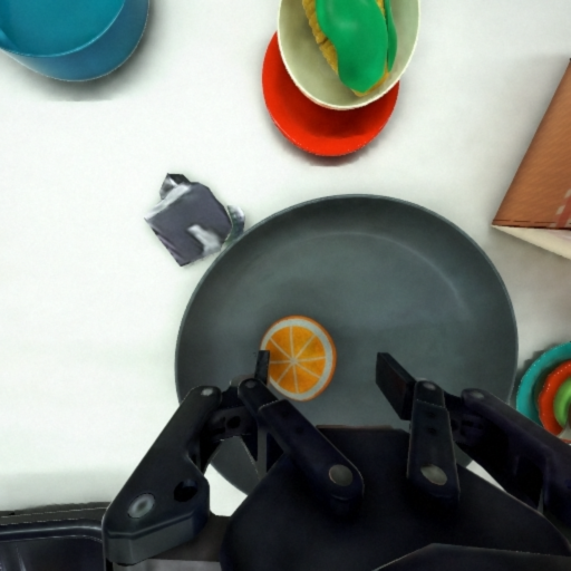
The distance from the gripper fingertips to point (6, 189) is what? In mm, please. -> 262
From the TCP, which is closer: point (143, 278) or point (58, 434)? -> point (143, 278)
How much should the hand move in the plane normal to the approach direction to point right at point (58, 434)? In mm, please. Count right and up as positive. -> (-221, -85)
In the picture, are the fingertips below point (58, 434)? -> no
